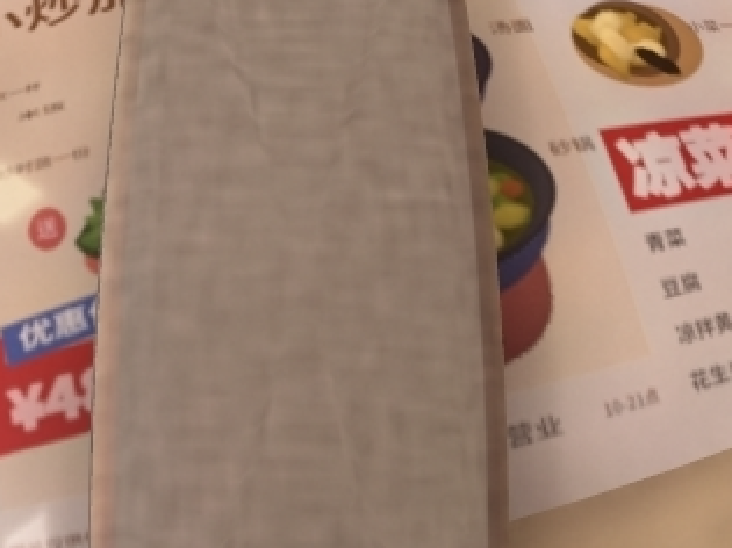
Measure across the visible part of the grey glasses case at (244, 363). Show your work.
Real size ≈ 5.7 cm
Endpoints: (92, 363), (504, 363)
Size in the image = 504 − 92 = 412 px
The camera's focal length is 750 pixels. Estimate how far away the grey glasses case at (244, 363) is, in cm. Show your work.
Depth = focal length × real size ÷ size in the image = 750 × 5.7 ÷ 412 = 10.4 cm
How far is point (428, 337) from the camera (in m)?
0.101
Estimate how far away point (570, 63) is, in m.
0.147
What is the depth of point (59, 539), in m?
0.128
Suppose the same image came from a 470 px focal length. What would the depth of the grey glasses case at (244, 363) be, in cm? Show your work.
Depth = focal length × real size ÷ size in the image = 470 × 5.7 ÷ 412 = 6.5 cm
